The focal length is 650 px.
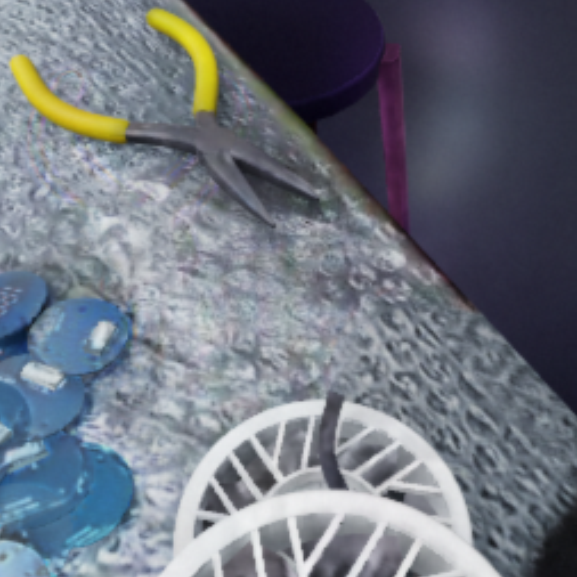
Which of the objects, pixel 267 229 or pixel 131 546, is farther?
pixel 267 229

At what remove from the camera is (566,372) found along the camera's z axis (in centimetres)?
106.4

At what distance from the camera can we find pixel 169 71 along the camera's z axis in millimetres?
326

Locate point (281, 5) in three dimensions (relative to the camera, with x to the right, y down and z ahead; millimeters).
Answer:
(-7, -367, 911)

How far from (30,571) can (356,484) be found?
9.3 cm

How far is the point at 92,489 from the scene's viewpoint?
0.630ft

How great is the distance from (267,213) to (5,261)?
0.332ft

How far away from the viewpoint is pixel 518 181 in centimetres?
135.4

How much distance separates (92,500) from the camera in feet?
0.623

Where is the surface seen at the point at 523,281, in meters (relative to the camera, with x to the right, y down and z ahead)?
(0.432, -0.008, 1.189)

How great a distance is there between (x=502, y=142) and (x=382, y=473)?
1.372 m

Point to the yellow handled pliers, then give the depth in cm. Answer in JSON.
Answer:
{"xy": [222, 165], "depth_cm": 27.1}

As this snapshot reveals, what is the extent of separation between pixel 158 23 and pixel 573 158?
125.5 centimetres

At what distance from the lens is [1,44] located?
1.127 feet

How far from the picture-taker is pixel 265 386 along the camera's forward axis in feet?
0.711

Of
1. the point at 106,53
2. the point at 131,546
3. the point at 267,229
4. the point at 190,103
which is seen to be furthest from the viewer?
the point at 106,53

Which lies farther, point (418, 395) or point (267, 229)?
point (267, 229)

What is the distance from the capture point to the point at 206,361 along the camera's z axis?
0.224 meters
